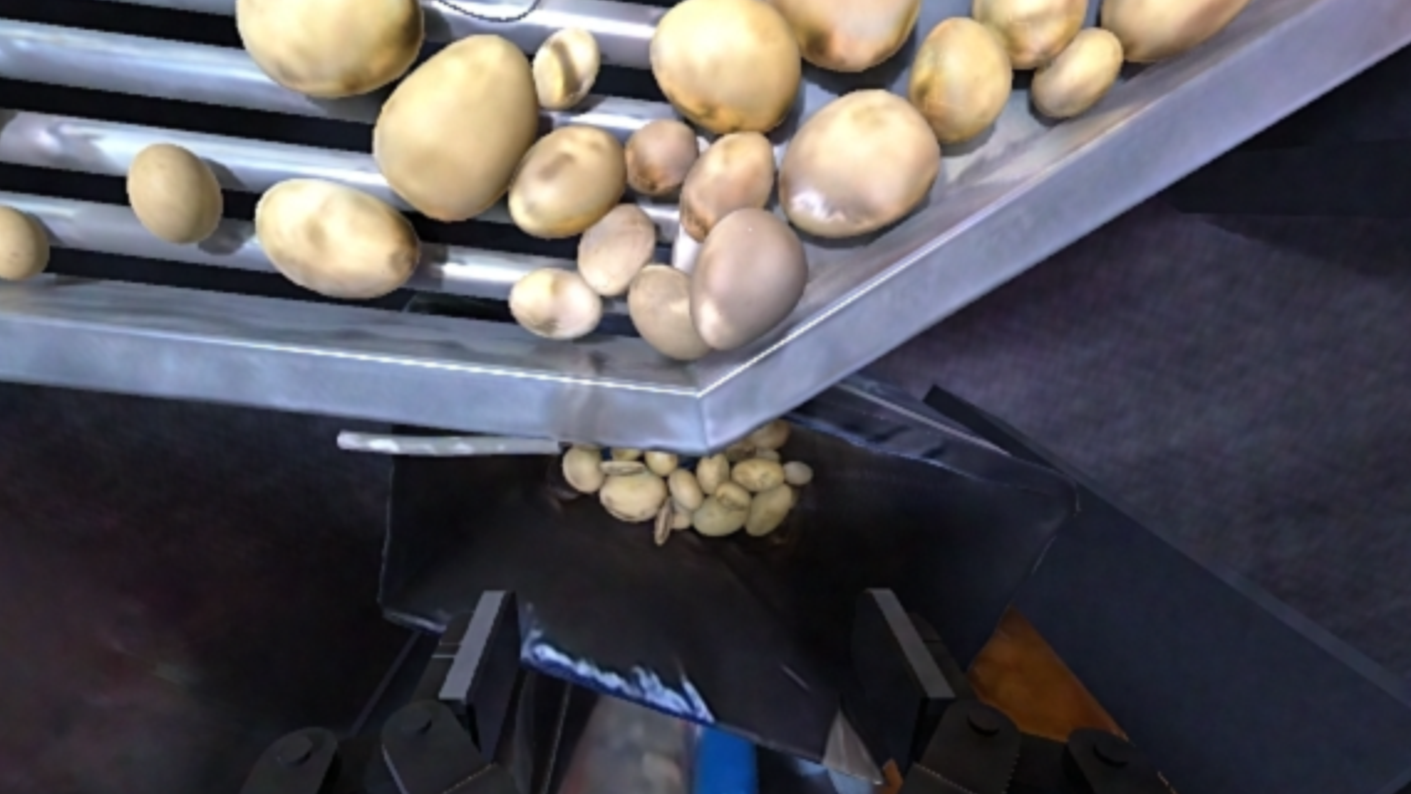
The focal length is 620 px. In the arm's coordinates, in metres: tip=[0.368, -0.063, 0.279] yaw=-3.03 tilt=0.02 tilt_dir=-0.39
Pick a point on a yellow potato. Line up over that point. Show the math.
Yellow potato: pixel (343, 16)
Spot straight below the gripper: (676, 387)
Gap right in the image ≈ -0.107 m
Gap up in the image ≈ 0.150 m
Image right, in the arm's axes = (cos(yaw), sin(yaw)) = (cos(-3.03), sin(-3.03)) = (-0.994, -0.111)
Image up, in the arm's axes = (-sin(yaw), cos(yaw)) = (0.111, -0.994)
Move = gap right * image right + gap up * image up = -0.107 * (-0.994, -0.111) + 0.150 * (0.111, -0.994) = (0.123, -0.137) m
New position = tip + move = (0.368, -0.063) + (0.123, -0.137) = (0.491, -0.200) m
Distance to move = sqrt(0.123^2 + (-0.137)^2) = 0.184 m
Already lined up (within 0.02 m)? 0.184 >= 0.02, so no
